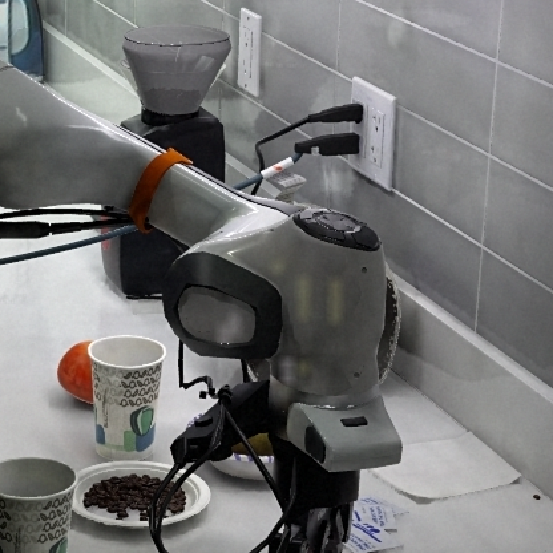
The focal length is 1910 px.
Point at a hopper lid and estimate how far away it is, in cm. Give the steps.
Pixel: (185, 31)
Opposite edges: (123, 34), (229, 34)
Size in pixels = 229 - 123 = 106 px
True size ≈ 13.7 cm
Distance = focal length · true size / size in pixels = 1910 · 13.7 / 106 = 246.9 cm
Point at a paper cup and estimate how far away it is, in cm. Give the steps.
Pixel: (126, 434)
Opposite edges: (93, 398), (158, 398)
Size in pixels = 158 - 93 = 65 px
True size ≈ 6.9 cm
Distance = focal length · true size / size in pixels = 1910 · 6.9 / 65 = 202.8 cm
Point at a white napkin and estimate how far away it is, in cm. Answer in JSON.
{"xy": [418, 476], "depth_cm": 200.3}
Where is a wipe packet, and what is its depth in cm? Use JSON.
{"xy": [379, 517], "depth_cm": 190.3}
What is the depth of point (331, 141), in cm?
233.4
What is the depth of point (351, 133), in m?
2.353
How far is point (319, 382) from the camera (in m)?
1.496
